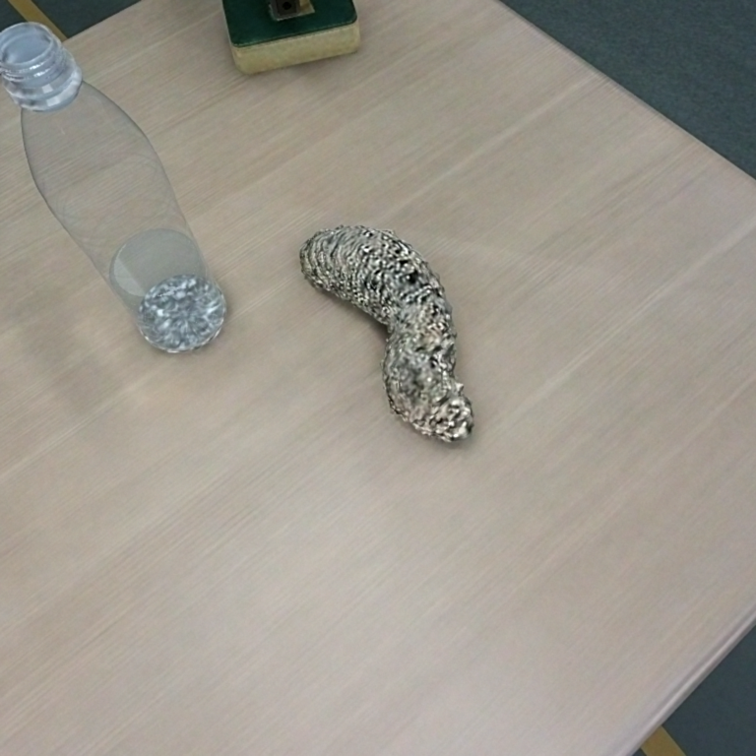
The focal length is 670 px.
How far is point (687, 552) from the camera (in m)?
0.39
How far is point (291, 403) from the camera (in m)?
0.44
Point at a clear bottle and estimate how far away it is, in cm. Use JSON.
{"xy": [104, 193], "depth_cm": 31.6}
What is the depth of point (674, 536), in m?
0.39
